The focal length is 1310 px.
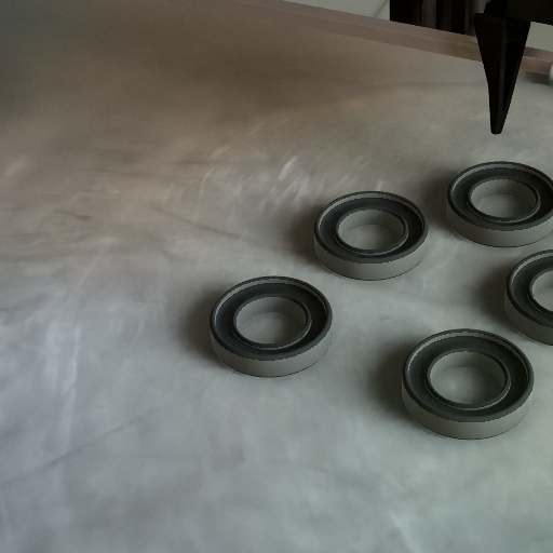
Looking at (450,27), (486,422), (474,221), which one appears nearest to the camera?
(486,422)

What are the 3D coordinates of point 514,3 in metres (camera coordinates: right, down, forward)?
(0.143, -0.164, 0.789)

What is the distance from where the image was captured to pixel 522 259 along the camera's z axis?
810 mm

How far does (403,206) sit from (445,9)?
0.595 m

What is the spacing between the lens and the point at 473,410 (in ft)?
2.378

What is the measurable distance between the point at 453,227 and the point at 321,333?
0.145m

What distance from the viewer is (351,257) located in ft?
2.692

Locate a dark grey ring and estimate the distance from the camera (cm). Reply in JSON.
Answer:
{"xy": [419, 393], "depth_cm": 73.7}

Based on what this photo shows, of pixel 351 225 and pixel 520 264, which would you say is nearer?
pixel 520 264

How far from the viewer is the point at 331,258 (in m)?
0.830

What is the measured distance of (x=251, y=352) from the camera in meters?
0.770

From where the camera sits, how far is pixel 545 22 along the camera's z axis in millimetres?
783

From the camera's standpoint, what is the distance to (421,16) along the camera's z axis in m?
1.420

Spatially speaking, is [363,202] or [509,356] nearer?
[509,356]

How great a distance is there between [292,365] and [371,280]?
9.5 cm

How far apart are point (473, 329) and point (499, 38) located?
181 millimetres

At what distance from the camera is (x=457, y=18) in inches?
54.52

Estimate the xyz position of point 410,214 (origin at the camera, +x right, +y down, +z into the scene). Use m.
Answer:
(0.088, -0.041, 0.860)
